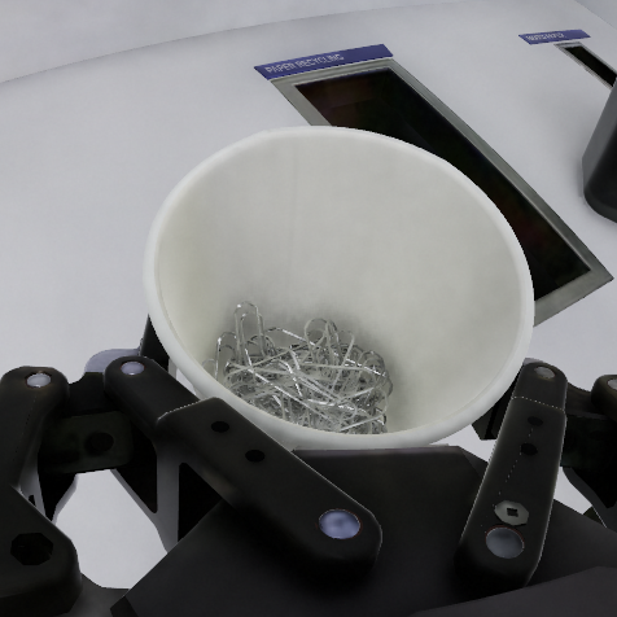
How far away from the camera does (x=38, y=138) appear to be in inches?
18.38

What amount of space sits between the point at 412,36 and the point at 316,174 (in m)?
0.612

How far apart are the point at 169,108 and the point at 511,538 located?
1.700 feet

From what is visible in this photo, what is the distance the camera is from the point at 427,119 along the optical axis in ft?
1.955

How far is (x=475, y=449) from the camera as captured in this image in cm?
36.4

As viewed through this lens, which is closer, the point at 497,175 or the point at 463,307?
the point at 463,307

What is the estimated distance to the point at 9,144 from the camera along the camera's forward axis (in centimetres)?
45.7

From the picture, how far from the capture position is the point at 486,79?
64.2cm

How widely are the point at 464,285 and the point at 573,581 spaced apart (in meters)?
0.116

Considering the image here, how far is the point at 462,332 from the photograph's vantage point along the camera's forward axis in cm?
15.7

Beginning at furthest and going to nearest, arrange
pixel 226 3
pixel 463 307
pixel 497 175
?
pixel 226 3
pixel 497 175
pixel 463 307

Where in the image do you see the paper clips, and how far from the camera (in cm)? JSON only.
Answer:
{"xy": [337, 393], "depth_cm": 18.9}

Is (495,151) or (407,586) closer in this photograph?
(407,586)

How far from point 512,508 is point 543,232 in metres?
0.483

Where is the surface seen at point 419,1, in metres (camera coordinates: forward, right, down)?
(0.736, 0.170, -0.425)

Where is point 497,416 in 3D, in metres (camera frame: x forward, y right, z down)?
(0.139, 0.047, 0.027)

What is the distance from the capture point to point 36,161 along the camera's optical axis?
17.70 inches

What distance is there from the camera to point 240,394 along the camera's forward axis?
0.629 ft
